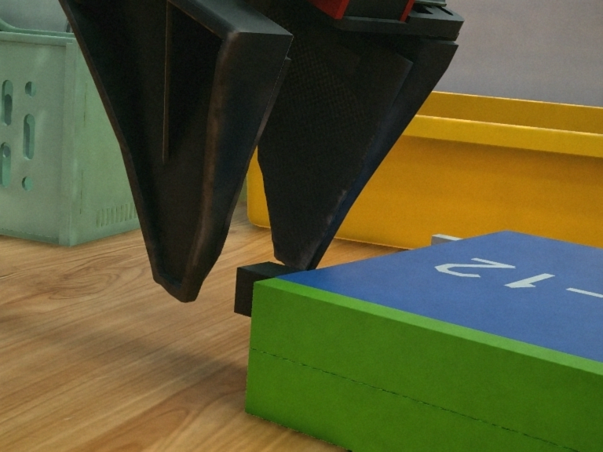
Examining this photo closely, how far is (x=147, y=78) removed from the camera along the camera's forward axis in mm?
281

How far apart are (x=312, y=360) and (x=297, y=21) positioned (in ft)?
0.33

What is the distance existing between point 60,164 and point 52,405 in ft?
0.67

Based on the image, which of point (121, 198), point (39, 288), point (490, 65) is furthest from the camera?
point (490, 65)

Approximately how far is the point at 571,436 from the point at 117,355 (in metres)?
0.15

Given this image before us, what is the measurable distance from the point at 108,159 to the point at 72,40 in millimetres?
60

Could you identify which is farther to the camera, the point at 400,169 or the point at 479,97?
the point at 479,97

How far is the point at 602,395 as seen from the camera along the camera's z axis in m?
0.23

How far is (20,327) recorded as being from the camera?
353mm

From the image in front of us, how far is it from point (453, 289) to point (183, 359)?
0.297 feet

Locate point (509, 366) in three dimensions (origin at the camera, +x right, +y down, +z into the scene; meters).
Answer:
(0.046, 0.031, 0.240)

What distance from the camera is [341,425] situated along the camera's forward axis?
27.0 cm

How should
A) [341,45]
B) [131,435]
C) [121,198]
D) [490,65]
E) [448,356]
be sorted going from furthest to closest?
[490,65]
[121,198]
[341,45]
[131,435]
[448,356]

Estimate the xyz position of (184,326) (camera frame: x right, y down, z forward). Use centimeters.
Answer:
(-4.0, 3.4, 36.9)

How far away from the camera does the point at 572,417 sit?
0.23 meters

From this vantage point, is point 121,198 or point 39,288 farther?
point 121,198

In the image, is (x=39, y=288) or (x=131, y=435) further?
(x=39, y=288)

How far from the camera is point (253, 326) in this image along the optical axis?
0.937 ft

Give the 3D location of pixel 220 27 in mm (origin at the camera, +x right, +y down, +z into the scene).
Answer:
(-18, -43, 237)

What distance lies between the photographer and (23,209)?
1.588 ft

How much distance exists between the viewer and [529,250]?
0.36 metres

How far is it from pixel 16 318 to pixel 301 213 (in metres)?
0.11

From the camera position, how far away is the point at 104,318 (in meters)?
0.37
